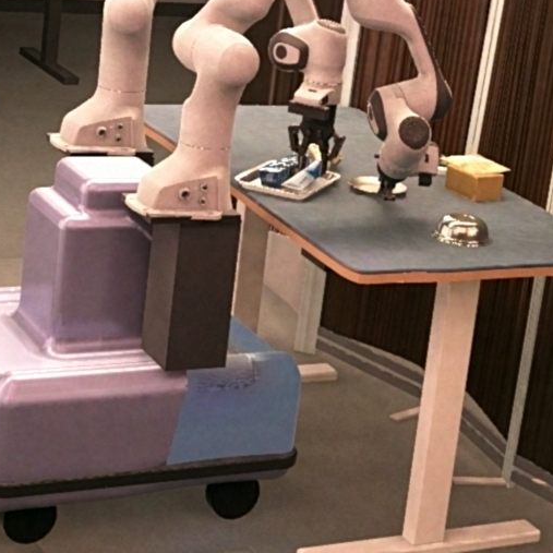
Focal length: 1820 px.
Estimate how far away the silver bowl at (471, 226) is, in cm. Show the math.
Physical span ≈ 10.9 cm
Opposite edges: (437, 225), (488, 233)
Apparent span = √((488 − 437)² + (233 − 225)²) = 52 px
Depth = focal length × physical span ÷ apparent span = 1820 × 10.9 ÷ 52 = 381.5 cm
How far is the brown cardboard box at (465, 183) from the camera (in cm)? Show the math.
Physical span ≈ 13.6 cm
Opposite edges: (445, 180), (501, 189)
Apparent span = √((501 − 445)² + (189 − 180)²) = 57 px
Depth = focal length × physical span ÷ apparent span = 1820 × 13.6 ÷ 57 = 434.2 cm
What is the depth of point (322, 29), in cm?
402.5
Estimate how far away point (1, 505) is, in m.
3.734
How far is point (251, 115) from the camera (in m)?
4.785
